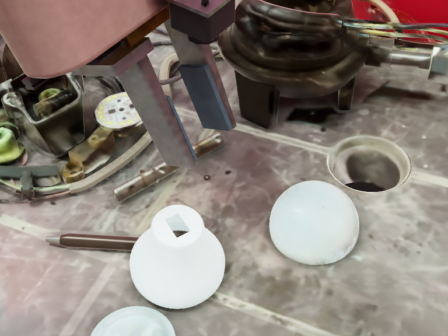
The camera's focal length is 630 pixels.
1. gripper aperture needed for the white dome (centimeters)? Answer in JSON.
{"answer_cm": 5.6}
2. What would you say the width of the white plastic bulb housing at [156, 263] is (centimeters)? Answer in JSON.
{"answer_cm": 5.5}
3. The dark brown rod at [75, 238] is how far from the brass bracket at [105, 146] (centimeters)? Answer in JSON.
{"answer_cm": 8.2}
